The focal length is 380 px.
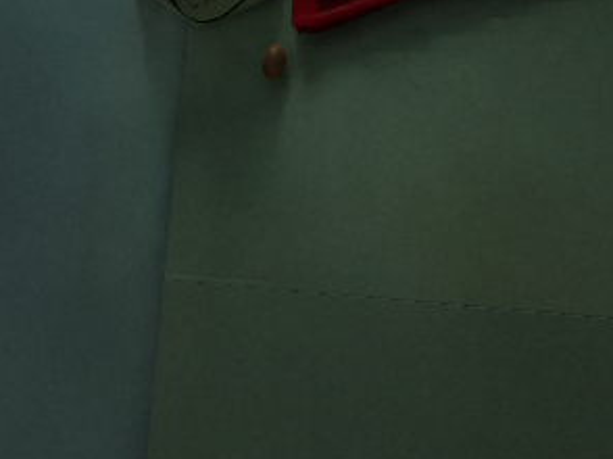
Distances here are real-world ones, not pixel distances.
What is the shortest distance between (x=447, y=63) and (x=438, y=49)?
0.02 m

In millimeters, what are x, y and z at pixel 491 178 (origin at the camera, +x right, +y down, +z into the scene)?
(197, -63, 456)

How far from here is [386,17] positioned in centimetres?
52.5

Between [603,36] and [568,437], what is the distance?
1.283ft

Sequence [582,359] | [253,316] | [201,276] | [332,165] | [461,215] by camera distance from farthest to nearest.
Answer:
[201,276]
[253,316]
[332,165]
[461,215]
[582,359]

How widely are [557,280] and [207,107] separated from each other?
0.56 meters

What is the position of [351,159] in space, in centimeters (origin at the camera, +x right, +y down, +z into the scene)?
(5.5, -10.2, 53.0)

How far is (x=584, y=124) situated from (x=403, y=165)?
0.18 meters

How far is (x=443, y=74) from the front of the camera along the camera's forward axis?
0.49 m

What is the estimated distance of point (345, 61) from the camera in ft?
1.80

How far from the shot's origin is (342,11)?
0.52 m

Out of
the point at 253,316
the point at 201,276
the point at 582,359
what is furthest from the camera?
the point at 201,276

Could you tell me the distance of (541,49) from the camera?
443mm

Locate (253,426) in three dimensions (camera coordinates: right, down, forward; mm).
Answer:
(-83, 265, 560)

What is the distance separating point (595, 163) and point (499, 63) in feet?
0.48

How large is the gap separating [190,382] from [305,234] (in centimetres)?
30.6

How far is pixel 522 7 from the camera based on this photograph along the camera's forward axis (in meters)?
0.45

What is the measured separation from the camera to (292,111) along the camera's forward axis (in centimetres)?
58.0

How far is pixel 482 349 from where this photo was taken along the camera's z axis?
1.471 feet

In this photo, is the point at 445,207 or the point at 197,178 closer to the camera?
the point at 445,207

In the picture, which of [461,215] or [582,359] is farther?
[461,215]

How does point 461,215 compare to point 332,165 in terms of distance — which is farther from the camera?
point 332,165

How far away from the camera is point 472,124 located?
468mm
